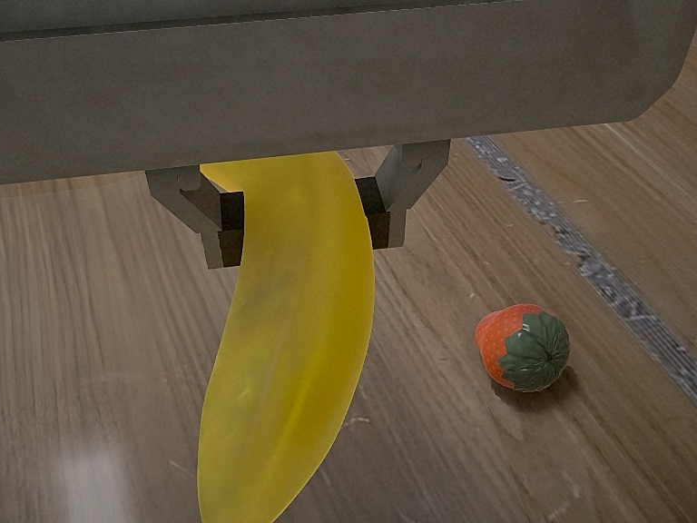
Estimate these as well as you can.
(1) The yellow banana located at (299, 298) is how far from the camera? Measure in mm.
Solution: Roughly 175 millimetres.
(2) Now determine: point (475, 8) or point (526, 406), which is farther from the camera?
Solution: Point (526, 406) is further away.
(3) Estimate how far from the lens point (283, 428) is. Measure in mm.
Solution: Close to 158 millimetres.
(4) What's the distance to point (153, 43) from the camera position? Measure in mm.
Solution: Roughly 159 millimetres.
